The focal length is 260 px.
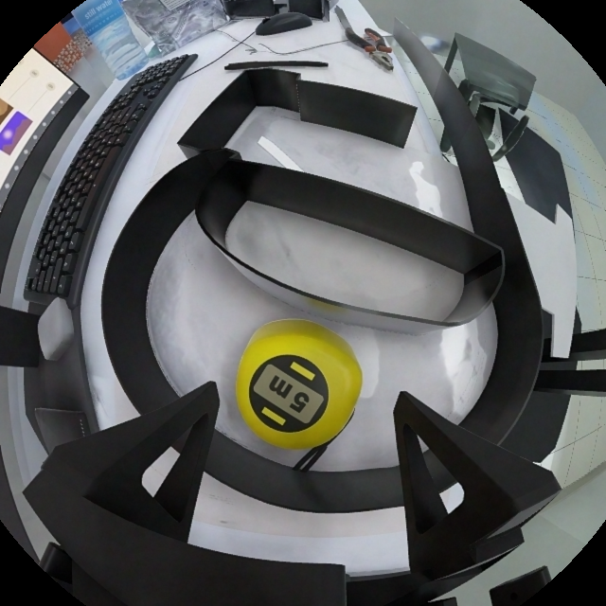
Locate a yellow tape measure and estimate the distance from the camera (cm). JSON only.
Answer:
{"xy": [302, 396], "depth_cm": 12.1}

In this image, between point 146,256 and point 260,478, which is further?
point 146,256

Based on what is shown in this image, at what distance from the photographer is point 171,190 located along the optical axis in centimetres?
15.6

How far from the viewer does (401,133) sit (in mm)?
173

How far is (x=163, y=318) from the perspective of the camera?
17.2cm

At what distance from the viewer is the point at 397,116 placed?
158mm

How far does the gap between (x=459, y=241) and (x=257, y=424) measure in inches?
6.03

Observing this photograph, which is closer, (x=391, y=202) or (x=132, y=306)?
(x=391, y=202)

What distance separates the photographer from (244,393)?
12.4 centimetres

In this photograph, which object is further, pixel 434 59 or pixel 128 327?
pixel 434 59

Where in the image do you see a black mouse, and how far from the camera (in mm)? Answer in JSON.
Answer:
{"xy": [288, 22], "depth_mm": 247}

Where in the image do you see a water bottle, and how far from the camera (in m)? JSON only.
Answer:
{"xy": [131, 68], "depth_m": 0.268}

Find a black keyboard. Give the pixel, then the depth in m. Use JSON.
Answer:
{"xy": [67, 276], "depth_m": 0.175}

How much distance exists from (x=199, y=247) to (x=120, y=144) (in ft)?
0.654

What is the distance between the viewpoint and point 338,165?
0.188 m

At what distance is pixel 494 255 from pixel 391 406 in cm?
11.5

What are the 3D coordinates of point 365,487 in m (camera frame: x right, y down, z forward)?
(0.036, 0.105, 0.118)

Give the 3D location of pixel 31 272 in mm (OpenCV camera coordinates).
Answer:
(-342, -39, 191)

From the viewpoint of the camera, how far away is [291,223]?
17.9cm

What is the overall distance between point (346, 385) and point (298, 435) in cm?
3.5

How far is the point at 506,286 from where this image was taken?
138mm

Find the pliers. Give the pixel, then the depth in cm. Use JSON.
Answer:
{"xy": [386, 62], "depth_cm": 21.4}
